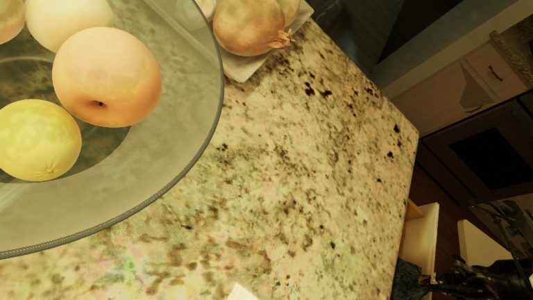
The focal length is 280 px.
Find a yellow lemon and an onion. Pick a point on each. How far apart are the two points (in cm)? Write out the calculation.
Yellow lemon: at (52, 147), depth ≈ 20.0 cm
Onion: at (237, 24), depth ≈ 34.5 cm
Difference across the image ≈ 19.0 cm
Depth difference = 34.5 − 20.0 = 14.5 cm
Straight-line distance = √(difference across the image² + depth difference²) = √(19.0² + 14.5²) = 23.9 cm
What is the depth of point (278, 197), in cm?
36.9
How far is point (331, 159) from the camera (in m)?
0.450
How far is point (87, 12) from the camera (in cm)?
24.3
